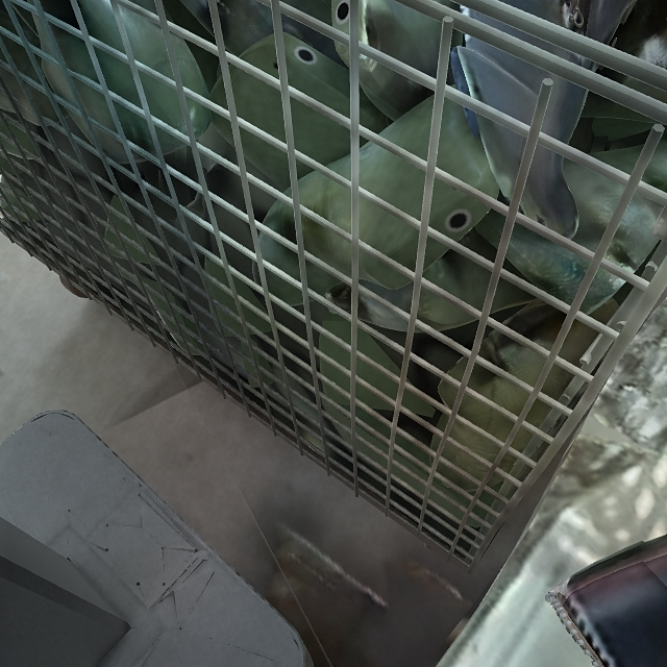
Seen from the camera, the grey wire basket at (596, 359) lies at a depth of 41.8 centimetres.
Relative to the camera, the spot at (106, 656) is deeper than the spot at (117, 75) by 24.7 centimetres.
The distance between the lens and the spot at (93, 41) is 50.0 centimetres.
From where the picture was taken, the spot at (292, 244) is about 53.1 centimetres away.
Straight-line distance, the spot at (357, 347) to the spot at (93, 41): 37.2 centimetres.
Out of the spot at (444, 397) and the spot at (357, 347), the one further from the camera is the spot at (357, 347).
From the viewpoint of this photo, the spot at (69, 507) is 87.9 centimetres away.
The segment joining the grey wire basket at (596, 359) and the spot at (117, 75) has a length of 41.5 centimetres.
